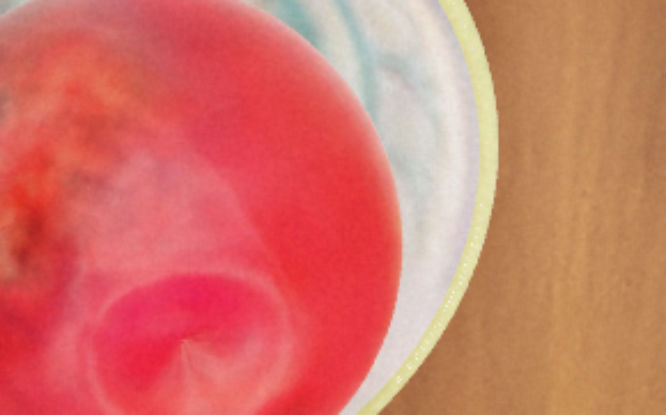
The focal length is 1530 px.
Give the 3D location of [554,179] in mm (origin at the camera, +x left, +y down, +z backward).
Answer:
(-42, -5, -294)

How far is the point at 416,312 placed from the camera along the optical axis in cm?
25.7

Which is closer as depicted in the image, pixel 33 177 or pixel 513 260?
pixel 33 177

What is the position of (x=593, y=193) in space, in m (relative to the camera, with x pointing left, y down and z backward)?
(-0.050, -0.003, -0.298)

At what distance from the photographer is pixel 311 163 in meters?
0.203

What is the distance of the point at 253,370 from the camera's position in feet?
0.672

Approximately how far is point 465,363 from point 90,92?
0.133 meters

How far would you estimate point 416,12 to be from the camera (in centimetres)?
23.3

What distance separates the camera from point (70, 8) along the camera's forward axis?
0.698 feet

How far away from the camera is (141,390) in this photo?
0.662 feet

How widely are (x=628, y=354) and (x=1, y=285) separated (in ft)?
0.538

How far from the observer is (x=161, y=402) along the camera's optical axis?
0.667 ft

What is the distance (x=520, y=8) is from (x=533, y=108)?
0.81 inches

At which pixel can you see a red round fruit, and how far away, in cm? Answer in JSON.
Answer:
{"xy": [180, 212], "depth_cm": 19.4}

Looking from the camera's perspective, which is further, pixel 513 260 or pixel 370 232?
pixel 513 260

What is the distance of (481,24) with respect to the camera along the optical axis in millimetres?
275

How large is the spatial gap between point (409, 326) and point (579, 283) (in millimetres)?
62
